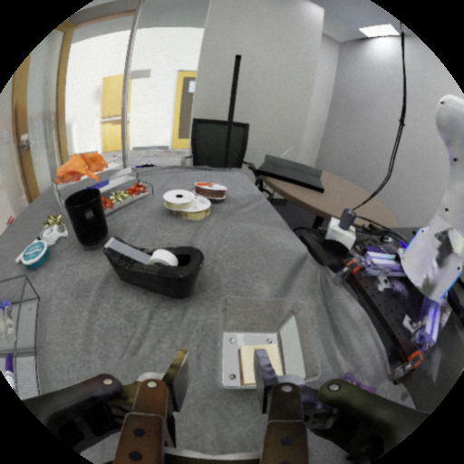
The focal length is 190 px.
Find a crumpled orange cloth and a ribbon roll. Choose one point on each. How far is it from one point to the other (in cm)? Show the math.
Crumpled orange cloth: pixel (92, 160), depth ~ 43.4 cm
Ribbon roll: pixel (186, 201), depth ~ 43.7 cm
Gap in the image plane ~ 35.2 cm
Depth gap = 43.7 - 43.4 = 0.3 cm
Distance = sqrt(gap in the image plane**2 + depth gap**2) = sqrt(35.2**2 + 0.3**2) = 35.2 cm
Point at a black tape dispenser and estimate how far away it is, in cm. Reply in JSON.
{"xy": [175, 281], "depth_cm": 23.4}
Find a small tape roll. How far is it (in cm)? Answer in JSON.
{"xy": [53, 232], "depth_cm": 29.5}
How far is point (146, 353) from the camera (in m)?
0.18
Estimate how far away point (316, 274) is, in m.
0.35
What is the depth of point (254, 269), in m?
0.34
